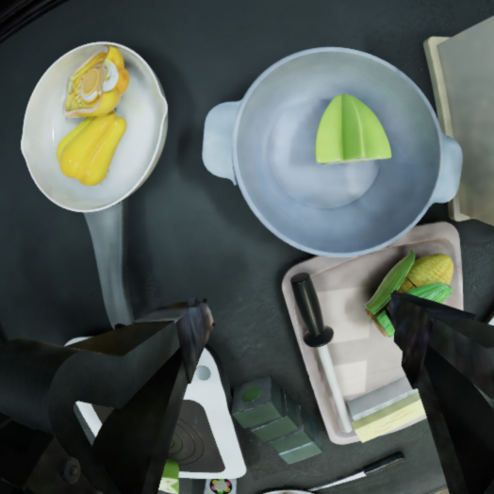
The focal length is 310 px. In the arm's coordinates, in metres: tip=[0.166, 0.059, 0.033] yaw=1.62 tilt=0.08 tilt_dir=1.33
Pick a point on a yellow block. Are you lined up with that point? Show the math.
Yellow block: pixel (384, 423)
Going straight down, the gripper lands at: (281, 233)
Offset right in the picture: about 0.091 m
Offset up in the picture: about -0.173 m
Picture right, in the arm's axes = (cos(yaw), sin(yaw)) = (cos(1.62), sin(1.62)) = (-0.049, 0.999)
Picture up, in the arm's axes = (-sin(yaw), cos(yaw)) = (-0.999, -0.049)
Move = offset right * picture right + offset up * picture up = 0.091 * (-0.049, 0.999) + (-0.173) * (-0.999, -0.049) = (0.168, 0.099) m
Target = tip + move = (0.166, 0.059) + (0.168, 0.099) = (0.334, 0.158) m
Distance to move = sqrt(0.168^2 + 0.099^2) = 0.195 m
Lined up (within 0.02 m)? 0.195 >= 0.02, so no
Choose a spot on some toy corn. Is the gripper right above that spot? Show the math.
Toy corn: pixel (403, 269)
Going straight down, the gripper lands at: (281, 233)
Offset right in the picture: about 0.086 m
Offset up in the picture: about -0.021 m
Picture right, in the arm's axes = (cos(yaw), sin(yaw)) = (cos(1.62), sin(1.62)) = (-0.049, 0.999)
Picture up, in the arm's axes = (-sin(yaw), cos(yaw)) = (-0.999, -0.049)
Move = offset right * picture right + offset up * picture up = 0.086 * (-0.049, 0.999) + (-0.021) * (-0.999, -0.049) = (0.017, 0.087) m
Target = tip + move = (0.166, 0.059) + (0.017, 0.087) = (0.183, 0.146) m
Distance to move = sqrt(0.017^2 + 0.087^2) = 0.089 m
Lined up (within 0.02 m)? 0.089 >= 0.02, so no
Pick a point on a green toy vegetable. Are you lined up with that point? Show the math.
Green toy vegetable: pixel (334, 142)
Going straight down, the gripper lands at: (281, 233)
Offset right in the picture: about 0.030 m
Offset up in the picture: about 0.064 m
Picture right, in the arm's axes = (cos(yaw), sin(yaw)) = (cos(1.62), sin(1.62)) = (-0.049, 0.999)
Picture up, in the arm's axes = (-sin(yaw), cos(yaw)) = (-0.999, -0.049)
Move = offset right * picture right + offset up * picture up = 0.030 * (-0.049, 0.999) + 0.064 * (-0.999, -0.049) = (-0.065, 0.027) m
Target = tip + move = (0.166, 0.059) + (-0.065, 0.027) = (0.101, 0.086) m
Distance to move = sqrt((-0.065)^2 + 0.027^2) = 0.070 m
Lined up (within 0.02 m)? 0.070 >= 0.02, so no
